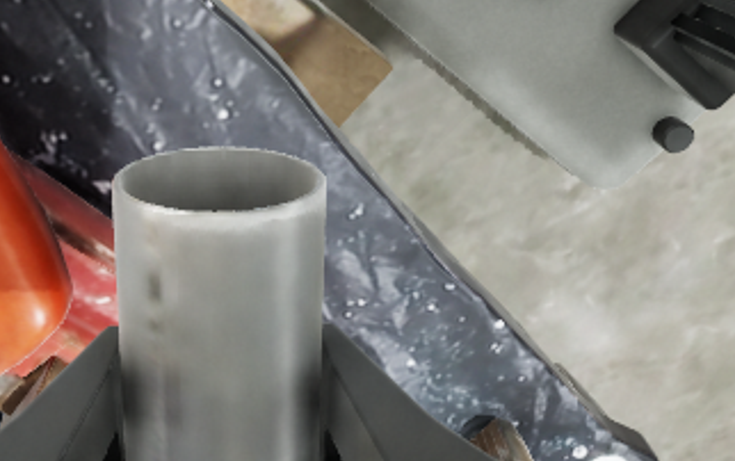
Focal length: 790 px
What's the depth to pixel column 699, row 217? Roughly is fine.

The depth is 55 inches.

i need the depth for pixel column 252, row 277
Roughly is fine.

3 inches.

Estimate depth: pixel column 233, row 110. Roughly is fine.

About 8 inches from the camera.

